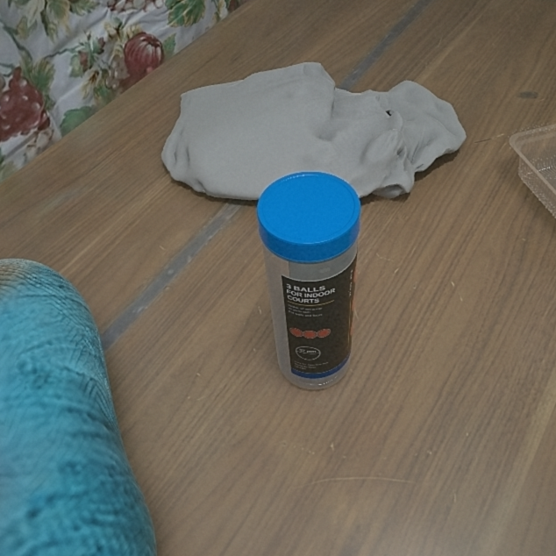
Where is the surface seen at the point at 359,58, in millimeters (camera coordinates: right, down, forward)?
(114, -307, 775)

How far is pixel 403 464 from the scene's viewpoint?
1.375 feet

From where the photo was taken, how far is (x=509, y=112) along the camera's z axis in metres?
0.676

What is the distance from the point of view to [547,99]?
2.254 feet

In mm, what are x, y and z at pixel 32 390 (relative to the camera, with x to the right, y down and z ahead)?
(-162, 75, 367)

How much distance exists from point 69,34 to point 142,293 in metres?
0.369

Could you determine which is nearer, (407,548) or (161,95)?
(407,548)

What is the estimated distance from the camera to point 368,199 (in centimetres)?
59.9

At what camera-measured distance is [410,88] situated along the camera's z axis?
669 mm

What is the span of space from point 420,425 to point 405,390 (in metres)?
0.032

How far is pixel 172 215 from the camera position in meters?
0.605

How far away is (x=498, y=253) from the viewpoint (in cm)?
54.0

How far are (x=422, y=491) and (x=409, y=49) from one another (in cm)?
61.2

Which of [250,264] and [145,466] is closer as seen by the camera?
[145,466]

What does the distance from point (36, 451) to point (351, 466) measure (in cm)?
22.2

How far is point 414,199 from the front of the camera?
0.594 m

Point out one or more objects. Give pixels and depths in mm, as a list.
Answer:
- bottle (310,295): 356 mm

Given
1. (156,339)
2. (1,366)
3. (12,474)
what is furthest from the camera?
(156,339)
